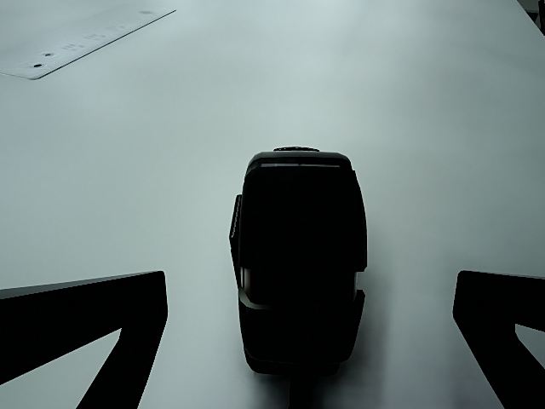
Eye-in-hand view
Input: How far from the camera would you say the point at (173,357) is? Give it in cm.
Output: 14.5 cm
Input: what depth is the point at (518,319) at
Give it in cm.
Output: 6.5 cm
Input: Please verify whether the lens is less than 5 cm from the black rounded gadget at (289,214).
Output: no
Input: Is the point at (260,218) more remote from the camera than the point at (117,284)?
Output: yes
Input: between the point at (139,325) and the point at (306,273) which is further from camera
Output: the point at (306,273)
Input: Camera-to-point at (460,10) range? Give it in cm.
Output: 54.7 cm
